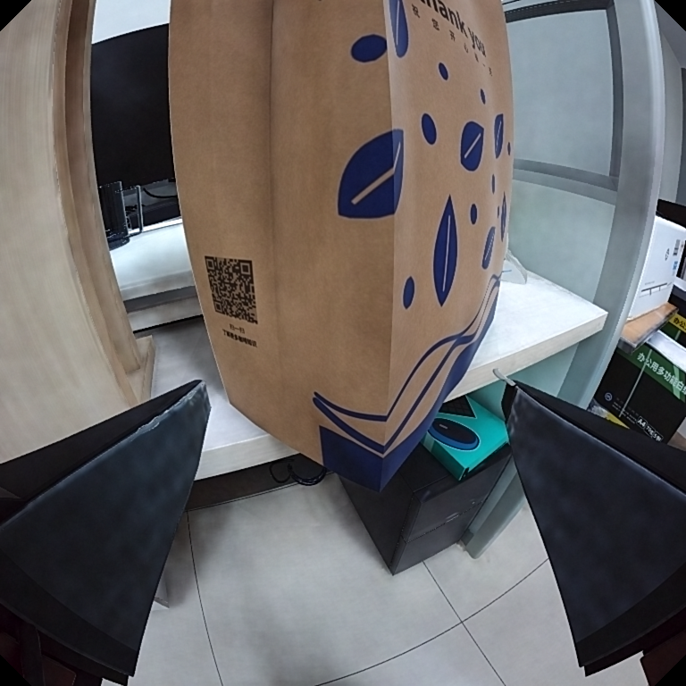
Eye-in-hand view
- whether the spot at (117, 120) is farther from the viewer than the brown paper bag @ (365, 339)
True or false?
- true
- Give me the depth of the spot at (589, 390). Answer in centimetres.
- approx. 35 centimetres
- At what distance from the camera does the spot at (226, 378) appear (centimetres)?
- approx. 18 centimetres
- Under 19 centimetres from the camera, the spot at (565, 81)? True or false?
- false
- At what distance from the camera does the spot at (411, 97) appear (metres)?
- approx. 0.08 metres
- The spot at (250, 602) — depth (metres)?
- approx. 0.61 metres
